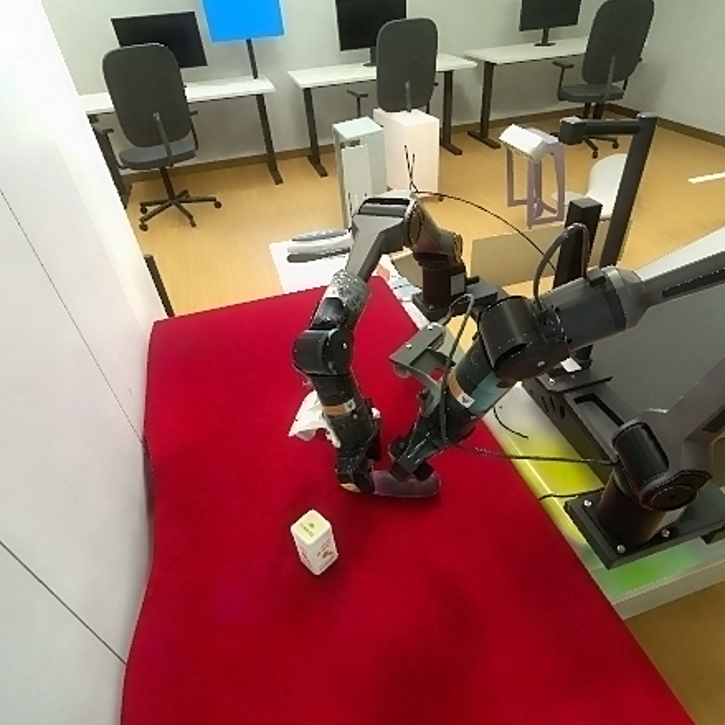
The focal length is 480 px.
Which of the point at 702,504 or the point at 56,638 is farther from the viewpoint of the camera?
the point at 702,504

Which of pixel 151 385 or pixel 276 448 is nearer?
pixel 276 448

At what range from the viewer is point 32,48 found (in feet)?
2.986

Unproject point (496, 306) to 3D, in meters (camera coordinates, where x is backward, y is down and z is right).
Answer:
(-0.423, -0.049, 0.120)

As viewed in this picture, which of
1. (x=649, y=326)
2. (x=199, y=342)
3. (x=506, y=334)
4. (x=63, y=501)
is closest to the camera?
(x=506, y=334)

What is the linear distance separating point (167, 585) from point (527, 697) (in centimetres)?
49.4

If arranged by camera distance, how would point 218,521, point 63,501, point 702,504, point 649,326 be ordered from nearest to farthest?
point 63,501 → point 702,504 → point 218,521 → point 649,326

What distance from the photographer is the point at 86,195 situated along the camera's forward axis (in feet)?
3.296

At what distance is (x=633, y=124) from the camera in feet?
2.043

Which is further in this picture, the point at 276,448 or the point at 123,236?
the point at 123,236

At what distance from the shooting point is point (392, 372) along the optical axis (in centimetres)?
100.3

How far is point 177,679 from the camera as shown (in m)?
0.583

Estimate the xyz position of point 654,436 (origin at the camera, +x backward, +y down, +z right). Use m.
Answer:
(-0.537, 0.087, 0.339)

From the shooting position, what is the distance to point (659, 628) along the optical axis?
1237 mm

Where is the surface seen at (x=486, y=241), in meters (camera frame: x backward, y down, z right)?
(-2.460, -0.613, 0.643)

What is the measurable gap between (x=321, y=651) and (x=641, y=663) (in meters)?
0.387

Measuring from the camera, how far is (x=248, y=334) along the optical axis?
1.158 metres

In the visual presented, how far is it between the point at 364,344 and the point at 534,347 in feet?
2.333

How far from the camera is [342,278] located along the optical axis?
0.645m

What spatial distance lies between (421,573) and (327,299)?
0.400 metres

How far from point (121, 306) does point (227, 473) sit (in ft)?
1.525

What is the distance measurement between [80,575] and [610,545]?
650 mm

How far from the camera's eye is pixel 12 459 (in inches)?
19.60
